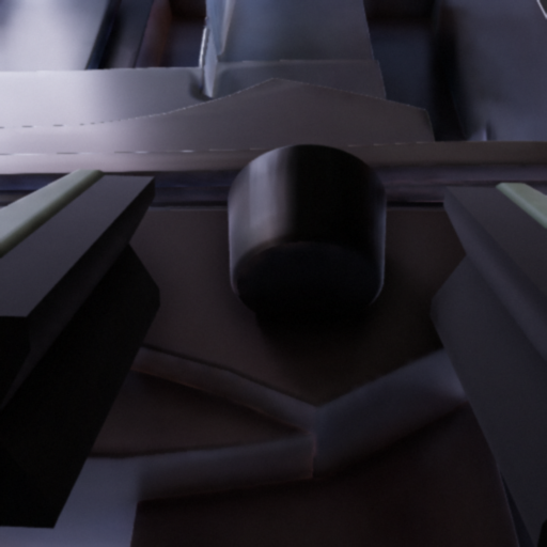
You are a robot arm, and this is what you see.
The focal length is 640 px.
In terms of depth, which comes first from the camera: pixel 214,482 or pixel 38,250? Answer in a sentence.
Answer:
Pixel 38,250 is in front.
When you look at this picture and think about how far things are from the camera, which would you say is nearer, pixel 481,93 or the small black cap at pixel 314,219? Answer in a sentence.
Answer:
The closer one is the small black cap at pixel 314,219.
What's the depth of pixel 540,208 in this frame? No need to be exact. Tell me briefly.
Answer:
Estimated at 8 centimeters.
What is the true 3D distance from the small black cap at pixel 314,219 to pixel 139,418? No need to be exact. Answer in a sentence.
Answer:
That's roughly 5 centimeters.
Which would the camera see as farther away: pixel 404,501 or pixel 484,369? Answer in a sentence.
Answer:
It would be pixel 404,501.
